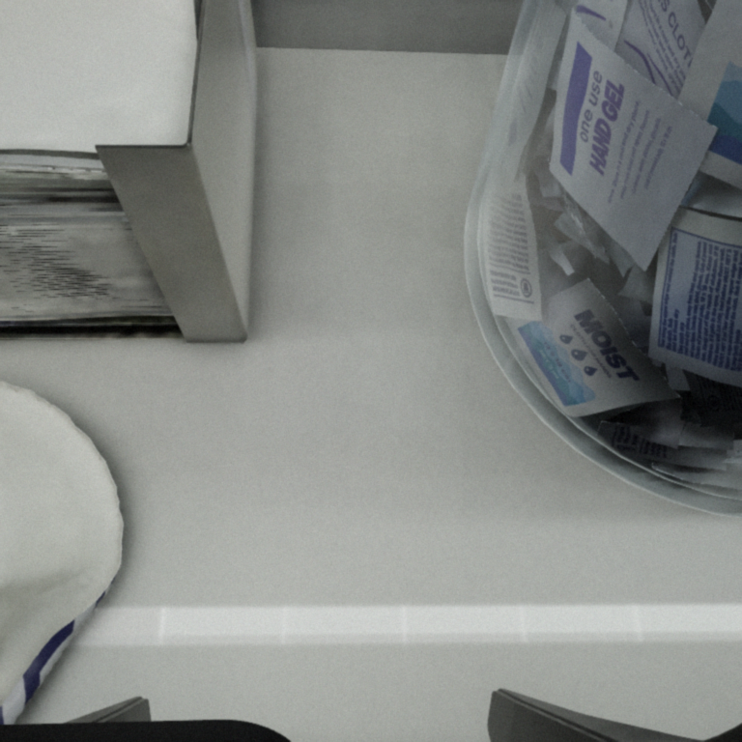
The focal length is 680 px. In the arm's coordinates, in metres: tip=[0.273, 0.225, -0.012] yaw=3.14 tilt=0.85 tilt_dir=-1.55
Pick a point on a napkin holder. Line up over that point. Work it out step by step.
Napkin holder: pixel (178, 197)
Going straight down, the gripper lands at: (328, 701)
Error right in the picture: about -0.041 m
Error up in the picture: about 0.130 m
Picture right, in the arm's axes = (cos(yaw), sin(yaw)) = (cos(3.14), sin(3.14)) = (-1.000, 0.002)
Picture up, in the arm's axes = (-sin(yaw), cos(yaw)) = (-0.002, -1.000)
Move = error right * picture right + error up * picture up = -0.041 * (-1.000, 0.002) + 0.130 * (-0.002, -1.000) = (0.041, -0.130) m
Target = tip + move = (0.273, 0.225) + (0.041, -0.130) = (0.314, 0.095) m
Length of the move = sqrt(0.041^2 + (-0.130)^2) = 0.136 m
Lined up before the move (within 0.02 m)? 0.136 >= 0.02, so no
